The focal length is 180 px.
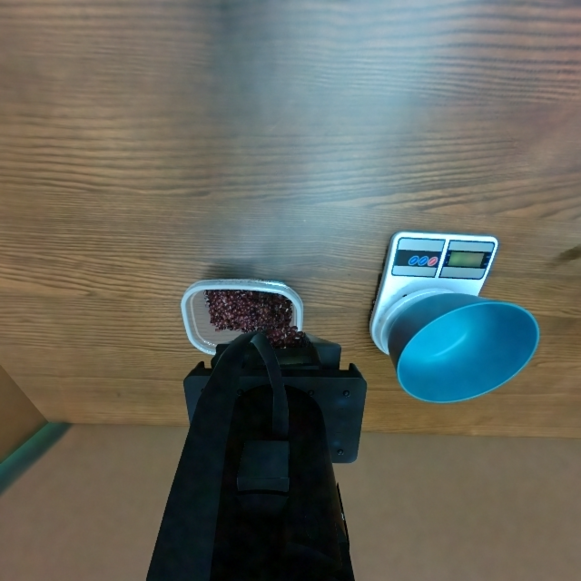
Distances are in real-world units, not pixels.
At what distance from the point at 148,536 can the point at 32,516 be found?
0.730 feet

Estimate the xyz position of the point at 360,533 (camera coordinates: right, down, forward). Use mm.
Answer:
(129, 445, 323)

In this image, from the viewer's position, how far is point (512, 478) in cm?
40.5

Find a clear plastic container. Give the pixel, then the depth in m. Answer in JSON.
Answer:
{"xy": [197, 312], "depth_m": 0.256}

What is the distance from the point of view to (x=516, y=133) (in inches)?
8.56

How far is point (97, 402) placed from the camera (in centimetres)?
42.2

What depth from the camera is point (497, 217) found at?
0.256m

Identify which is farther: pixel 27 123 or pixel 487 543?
pixel 487 543

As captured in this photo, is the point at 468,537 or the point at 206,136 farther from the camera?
the point at 468,537

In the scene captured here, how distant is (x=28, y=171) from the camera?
0.765ft

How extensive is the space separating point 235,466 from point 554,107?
0.454 m

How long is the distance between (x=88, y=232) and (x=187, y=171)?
0.184 m

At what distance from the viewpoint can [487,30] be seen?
183 millimetres

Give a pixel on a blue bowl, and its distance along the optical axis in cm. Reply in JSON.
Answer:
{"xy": [492, 342], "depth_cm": 26.0}

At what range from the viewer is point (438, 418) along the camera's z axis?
0.448m

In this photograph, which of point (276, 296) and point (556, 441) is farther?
point (556, 441)

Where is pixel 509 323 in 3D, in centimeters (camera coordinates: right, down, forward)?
(28.8, 4.3, 23.2)

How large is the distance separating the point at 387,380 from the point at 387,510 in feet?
0.790

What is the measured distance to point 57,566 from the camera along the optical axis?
0.277 m
